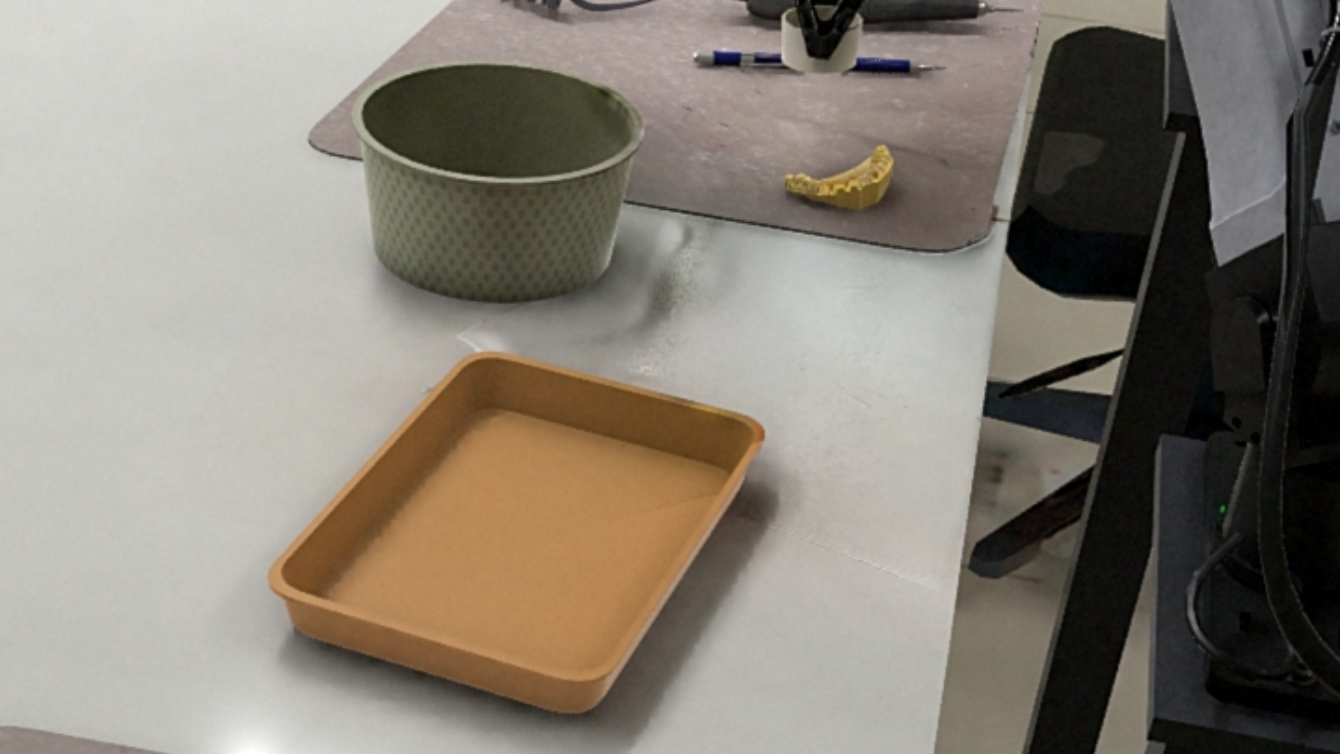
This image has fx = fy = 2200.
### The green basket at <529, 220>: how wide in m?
Around 0.134 metres

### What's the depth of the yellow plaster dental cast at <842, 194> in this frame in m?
Around 1.230 metres

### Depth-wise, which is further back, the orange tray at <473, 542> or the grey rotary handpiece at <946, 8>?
The grey rotary handpiece

